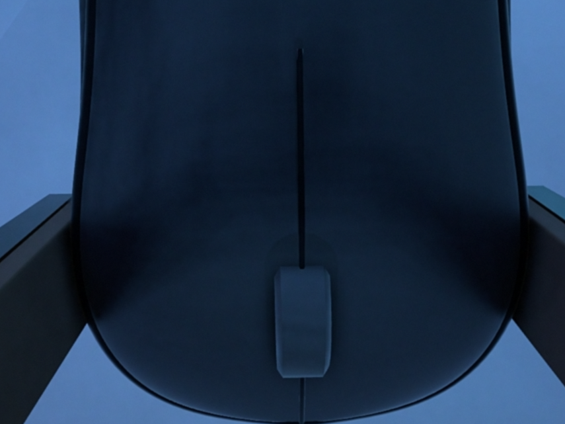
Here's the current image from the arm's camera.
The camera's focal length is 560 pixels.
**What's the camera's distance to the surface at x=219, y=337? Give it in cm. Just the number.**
6.7

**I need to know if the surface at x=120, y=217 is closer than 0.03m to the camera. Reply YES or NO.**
NO

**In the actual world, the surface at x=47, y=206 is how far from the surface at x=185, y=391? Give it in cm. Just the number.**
3.1

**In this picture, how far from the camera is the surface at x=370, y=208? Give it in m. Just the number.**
0.061

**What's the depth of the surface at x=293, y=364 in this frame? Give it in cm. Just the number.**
6.4

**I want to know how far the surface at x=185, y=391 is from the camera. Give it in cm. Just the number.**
7.5

